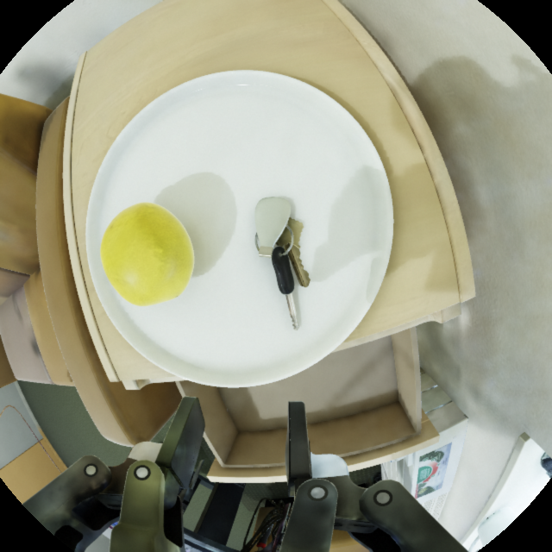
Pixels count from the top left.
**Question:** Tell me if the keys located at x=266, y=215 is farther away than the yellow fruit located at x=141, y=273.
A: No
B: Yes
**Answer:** B

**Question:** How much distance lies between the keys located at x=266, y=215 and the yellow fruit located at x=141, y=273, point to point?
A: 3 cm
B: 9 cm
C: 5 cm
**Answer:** B

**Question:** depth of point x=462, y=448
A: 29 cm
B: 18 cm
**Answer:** A

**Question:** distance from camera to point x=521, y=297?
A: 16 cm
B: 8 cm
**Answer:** A

